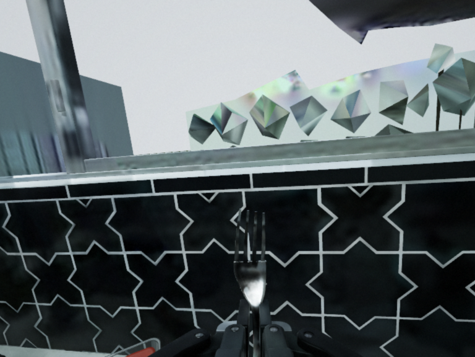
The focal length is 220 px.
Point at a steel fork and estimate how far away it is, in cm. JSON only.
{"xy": [250, 276], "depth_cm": 16.6}
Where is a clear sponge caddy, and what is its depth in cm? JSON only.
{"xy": [154, 341], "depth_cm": 36.9}
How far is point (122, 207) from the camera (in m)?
0.355
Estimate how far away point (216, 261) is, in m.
0.349
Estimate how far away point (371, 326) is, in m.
0.332
